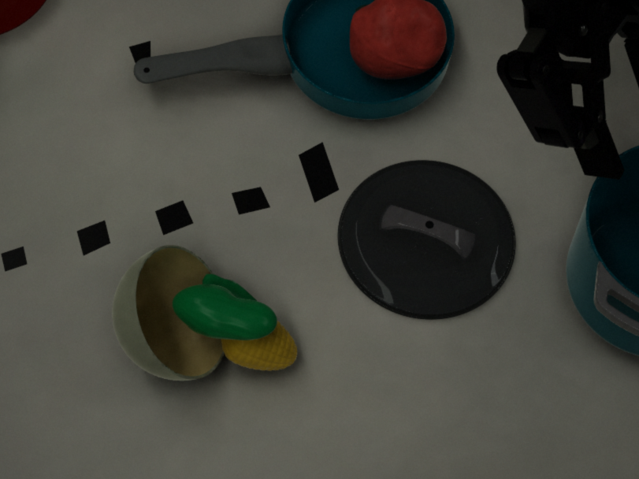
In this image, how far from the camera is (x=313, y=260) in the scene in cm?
86.7

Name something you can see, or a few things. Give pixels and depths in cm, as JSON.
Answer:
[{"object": "red toy", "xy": [394, 35], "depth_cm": 89.0}, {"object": "lid", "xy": [409, 243], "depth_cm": 86.1}]

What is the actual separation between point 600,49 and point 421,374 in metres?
0.241

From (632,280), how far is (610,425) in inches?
3.84

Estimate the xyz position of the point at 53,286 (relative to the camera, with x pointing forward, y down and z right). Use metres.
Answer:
(0.854, 0.029, -0.164)

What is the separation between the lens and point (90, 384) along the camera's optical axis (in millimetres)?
825

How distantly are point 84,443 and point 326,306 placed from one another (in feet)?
0.549

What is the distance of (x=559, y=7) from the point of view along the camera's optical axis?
0.669 metres

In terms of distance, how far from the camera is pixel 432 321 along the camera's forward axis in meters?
0.850

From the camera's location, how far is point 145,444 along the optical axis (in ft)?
2.655

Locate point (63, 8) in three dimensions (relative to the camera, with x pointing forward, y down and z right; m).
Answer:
(0.949, -0.158, -0.175)

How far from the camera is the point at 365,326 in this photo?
847 millimetres

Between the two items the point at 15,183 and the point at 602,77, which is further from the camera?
the point at 15,183

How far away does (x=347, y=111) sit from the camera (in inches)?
35.55

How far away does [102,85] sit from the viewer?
0.921 m

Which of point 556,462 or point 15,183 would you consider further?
point 15,183

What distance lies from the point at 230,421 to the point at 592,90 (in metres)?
0.290
